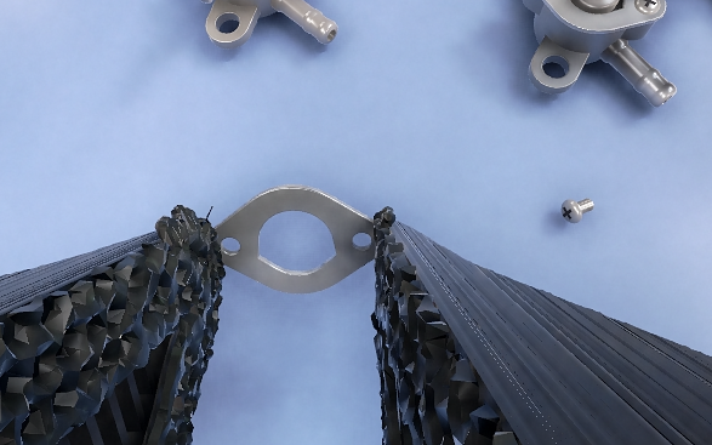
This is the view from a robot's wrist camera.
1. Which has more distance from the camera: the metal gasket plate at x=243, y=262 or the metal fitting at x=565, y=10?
metal fitting
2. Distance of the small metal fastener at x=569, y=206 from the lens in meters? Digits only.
0.121
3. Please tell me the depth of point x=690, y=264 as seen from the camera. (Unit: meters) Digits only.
0.121
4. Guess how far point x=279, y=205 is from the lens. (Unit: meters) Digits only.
0.092
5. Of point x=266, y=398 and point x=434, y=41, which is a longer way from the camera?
point x=434, y=41
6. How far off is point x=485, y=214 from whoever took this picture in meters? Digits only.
0.127
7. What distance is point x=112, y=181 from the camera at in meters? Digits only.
0.135
